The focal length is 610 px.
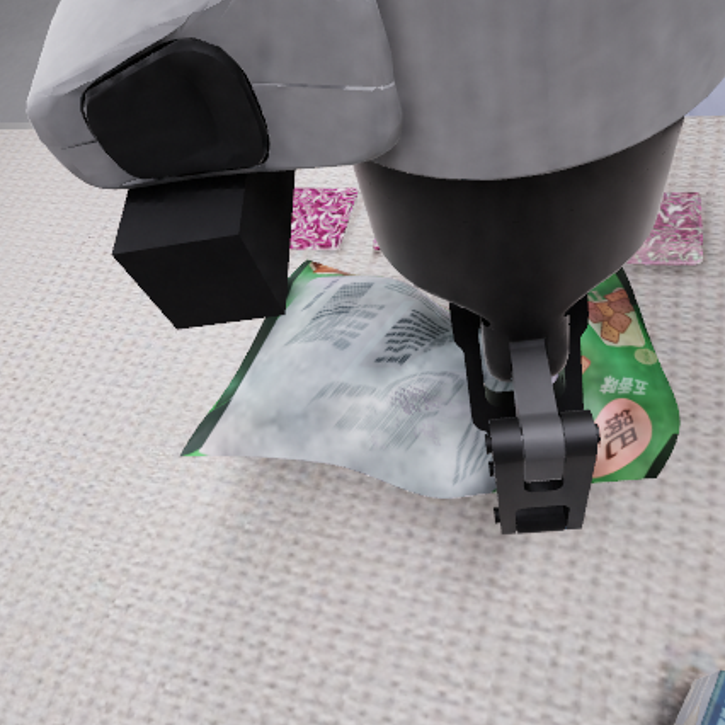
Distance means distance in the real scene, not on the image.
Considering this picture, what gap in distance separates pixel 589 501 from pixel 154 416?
0.257 m

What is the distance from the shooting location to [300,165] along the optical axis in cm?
11.1

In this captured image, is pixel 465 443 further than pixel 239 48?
Yes

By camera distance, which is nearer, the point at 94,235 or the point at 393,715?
the point at 393,715

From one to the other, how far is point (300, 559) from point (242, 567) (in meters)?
0.031

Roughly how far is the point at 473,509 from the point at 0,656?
0.852 feet

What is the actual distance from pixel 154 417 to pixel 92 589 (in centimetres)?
10.2

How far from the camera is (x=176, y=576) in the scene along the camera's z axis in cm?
32.2

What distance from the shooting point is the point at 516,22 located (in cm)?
7.9

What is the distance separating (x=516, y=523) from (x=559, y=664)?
0.404 feet

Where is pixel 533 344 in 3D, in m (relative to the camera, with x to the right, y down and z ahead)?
(0.045, -0.005, 0.157)

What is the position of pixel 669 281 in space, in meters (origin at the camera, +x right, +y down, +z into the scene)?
(0.177, -0.046, 0.344)

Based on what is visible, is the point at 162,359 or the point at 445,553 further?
the point at 162,359

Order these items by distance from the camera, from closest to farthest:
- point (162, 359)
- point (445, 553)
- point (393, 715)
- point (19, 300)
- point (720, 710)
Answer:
point (720, 710), point (393, 715), point (445, 553), point (162, 359), point (19, 300)

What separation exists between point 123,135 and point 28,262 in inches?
16.83

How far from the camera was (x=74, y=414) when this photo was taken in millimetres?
393

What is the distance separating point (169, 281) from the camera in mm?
122

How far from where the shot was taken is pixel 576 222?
12.0 centimetres

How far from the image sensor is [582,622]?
0.266m

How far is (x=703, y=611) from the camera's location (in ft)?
0.842

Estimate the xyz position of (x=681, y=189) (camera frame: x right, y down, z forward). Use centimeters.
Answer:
(19.9, -10.7, 37.5)

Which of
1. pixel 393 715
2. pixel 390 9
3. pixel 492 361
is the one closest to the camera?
pixel 390 9

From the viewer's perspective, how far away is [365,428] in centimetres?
24.5
